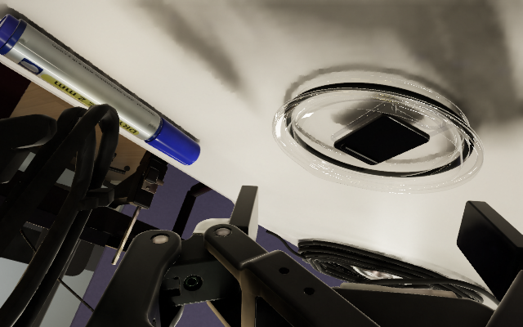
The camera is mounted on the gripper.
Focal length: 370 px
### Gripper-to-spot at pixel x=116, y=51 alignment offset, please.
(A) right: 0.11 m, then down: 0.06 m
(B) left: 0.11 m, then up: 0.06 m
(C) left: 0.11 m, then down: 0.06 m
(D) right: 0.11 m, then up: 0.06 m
(B)

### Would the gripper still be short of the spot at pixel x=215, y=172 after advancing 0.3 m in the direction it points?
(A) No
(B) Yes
(A)

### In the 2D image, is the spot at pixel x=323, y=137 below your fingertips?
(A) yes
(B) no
(B)

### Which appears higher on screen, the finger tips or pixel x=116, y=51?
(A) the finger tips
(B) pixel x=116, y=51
(B)

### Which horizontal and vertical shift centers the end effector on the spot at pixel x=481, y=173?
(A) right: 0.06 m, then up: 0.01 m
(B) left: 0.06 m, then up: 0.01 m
(A)

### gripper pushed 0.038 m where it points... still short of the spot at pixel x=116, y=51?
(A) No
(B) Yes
(A)

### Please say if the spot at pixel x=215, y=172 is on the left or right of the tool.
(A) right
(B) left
(B)

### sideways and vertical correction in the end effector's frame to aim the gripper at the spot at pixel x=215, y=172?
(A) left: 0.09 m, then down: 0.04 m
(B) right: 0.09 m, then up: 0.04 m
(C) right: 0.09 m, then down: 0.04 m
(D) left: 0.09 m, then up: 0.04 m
(A)

